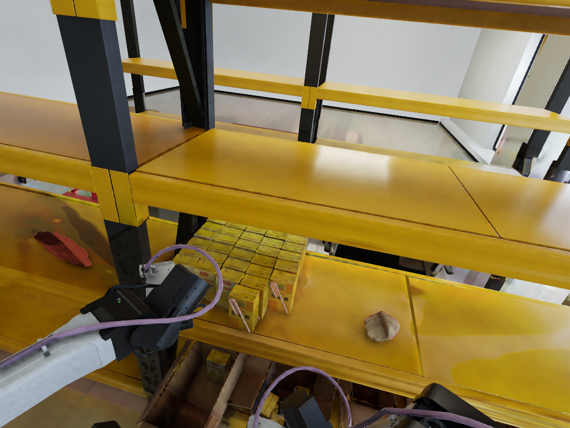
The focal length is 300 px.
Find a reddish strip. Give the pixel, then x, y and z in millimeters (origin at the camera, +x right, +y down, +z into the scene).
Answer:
(66, 252), at (-661, 117, 919)

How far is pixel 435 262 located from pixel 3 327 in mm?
1436

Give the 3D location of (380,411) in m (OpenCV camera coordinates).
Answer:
(0.121, 0.249, 0.383)

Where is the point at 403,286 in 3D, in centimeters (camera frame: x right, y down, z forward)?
(37.0, 22.5, 94.6)

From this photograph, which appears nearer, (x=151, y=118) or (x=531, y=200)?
(x=531, y=200)

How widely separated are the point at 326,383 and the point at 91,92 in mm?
887

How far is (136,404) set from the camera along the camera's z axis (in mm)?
1273

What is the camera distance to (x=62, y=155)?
62.2 cm

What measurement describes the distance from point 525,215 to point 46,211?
144.4cm

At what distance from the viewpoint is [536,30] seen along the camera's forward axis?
0.636 m

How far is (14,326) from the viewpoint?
3.625ft

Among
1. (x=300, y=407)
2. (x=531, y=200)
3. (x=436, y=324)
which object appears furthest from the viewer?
(x=436, y=324)

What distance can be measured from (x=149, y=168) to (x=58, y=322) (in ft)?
3.045

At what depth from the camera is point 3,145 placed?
0.635m

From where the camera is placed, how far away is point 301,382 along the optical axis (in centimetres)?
101.9

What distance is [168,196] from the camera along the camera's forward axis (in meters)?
0.577

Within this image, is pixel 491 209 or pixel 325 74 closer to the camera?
pixel 491 209

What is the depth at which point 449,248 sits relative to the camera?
501mm
